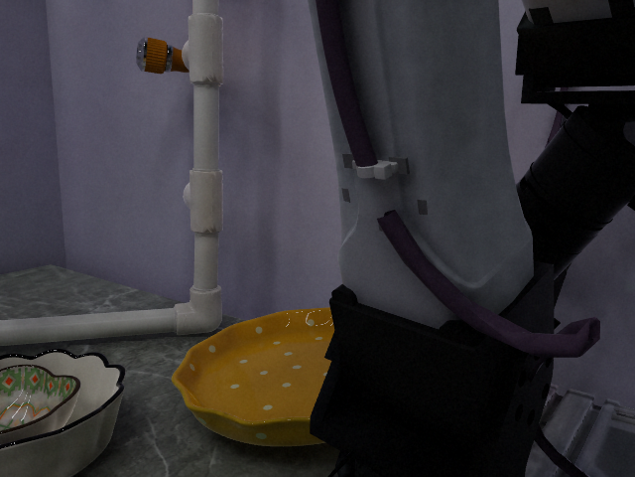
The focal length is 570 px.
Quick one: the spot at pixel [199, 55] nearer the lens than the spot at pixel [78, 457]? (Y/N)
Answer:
N
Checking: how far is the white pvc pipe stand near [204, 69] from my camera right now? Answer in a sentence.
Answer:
From the lens, the white pvc pipe stand near [204, 69] is about 21.7 inches away.
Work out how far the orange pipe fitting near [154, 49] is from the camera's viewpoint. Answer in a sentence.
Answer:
The distance between the lens and the orange pipe fitting near [154, 49] is 24.6 inches.
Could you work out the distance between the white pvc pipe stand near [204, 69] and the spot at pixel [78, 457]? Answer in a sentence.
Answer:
The segment joining the white pvc pipe stand near [204, 69] and the spot at pixel [78, 457] has a length of 14.3 inches.
